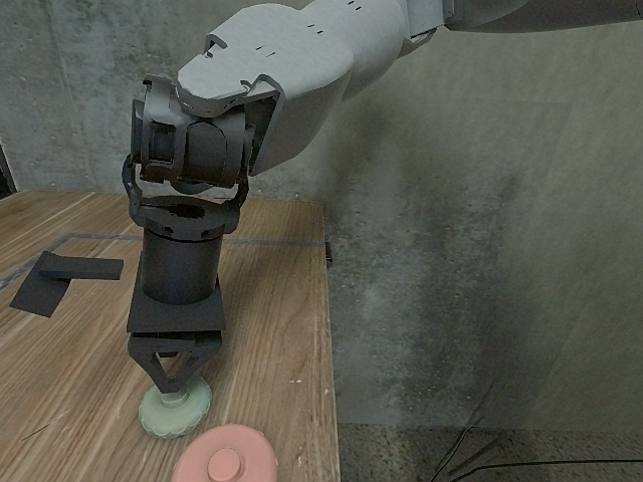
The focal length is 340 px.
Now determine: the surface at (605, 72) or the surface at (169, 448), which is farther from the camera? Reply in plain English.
The surface at (605, 72) is the farther one.

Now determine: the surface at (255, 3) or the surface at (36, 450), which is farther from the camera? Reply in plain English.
The surface at (255, 3) is the farther one.

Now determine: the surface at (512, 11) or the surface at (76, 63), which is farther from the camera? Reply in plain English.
The surface at (76, 63) is the farther one.

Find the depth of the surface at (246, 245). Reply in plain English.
637 mm.

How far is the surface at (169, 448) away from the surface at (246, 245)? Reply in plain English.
Around 379 mm.

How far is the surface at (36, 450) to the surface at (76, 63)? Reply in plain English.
Close to 749 mm.

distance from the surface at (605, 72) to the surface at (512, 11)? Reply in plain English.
541 mm or so.

